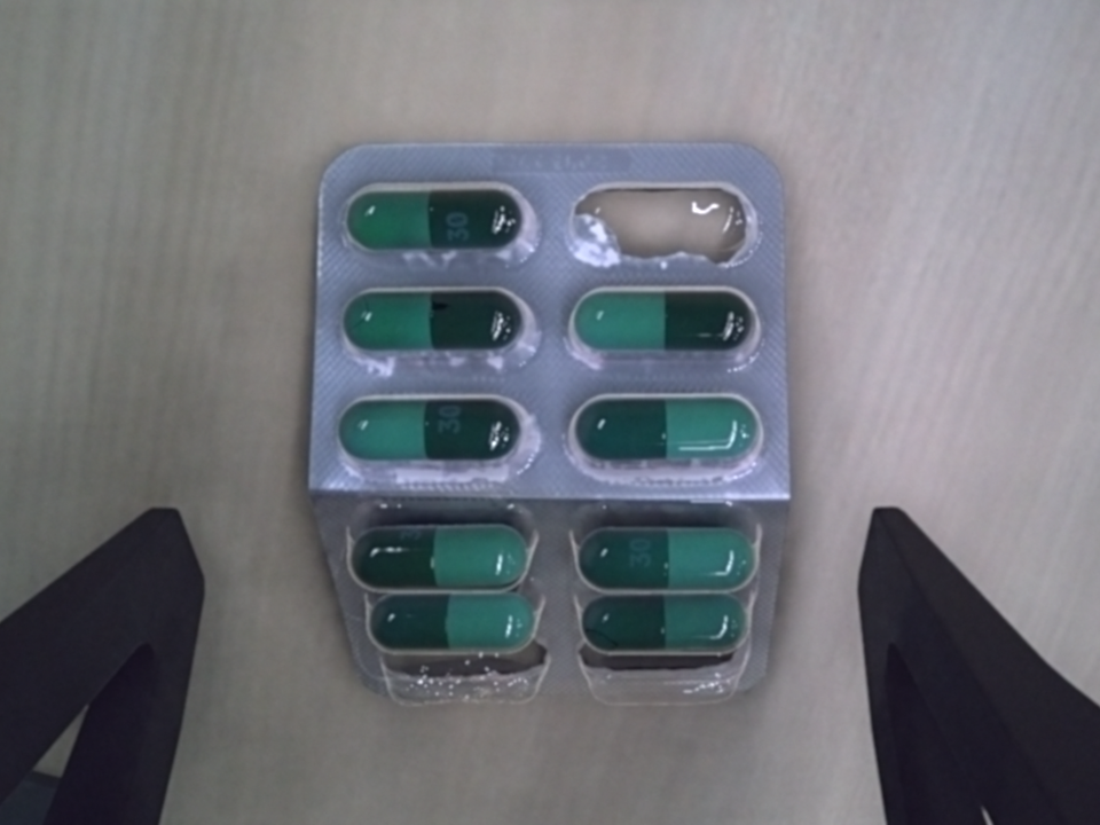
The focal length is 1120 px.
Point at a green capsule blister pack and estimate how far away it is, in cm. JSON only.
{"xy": [548, 510], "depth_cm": 13.1}
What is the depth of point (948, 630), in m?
0.10
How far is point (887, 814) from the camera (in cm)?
12.0
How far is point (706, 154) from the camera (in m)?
0.14
